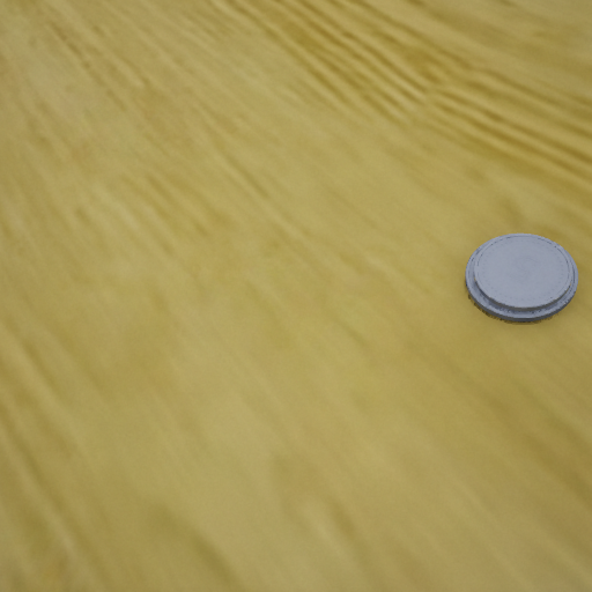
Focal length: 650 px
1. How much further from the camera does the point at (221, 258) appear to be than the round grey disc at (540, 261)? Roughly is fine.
Just about 3 cm.
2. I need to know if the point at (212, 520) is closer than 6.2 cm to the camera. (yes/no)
No.
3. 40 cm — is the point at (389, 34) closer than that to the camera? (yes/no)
Yes.
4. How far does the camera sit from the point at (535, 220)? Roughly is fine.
It's roughly 17 cm from the lens.
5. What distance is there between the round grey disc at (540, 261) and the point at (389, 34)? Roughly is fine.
Straight line: 12 cm.
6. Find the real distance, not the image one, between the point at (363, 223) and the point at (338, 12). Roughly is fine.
~11 cm
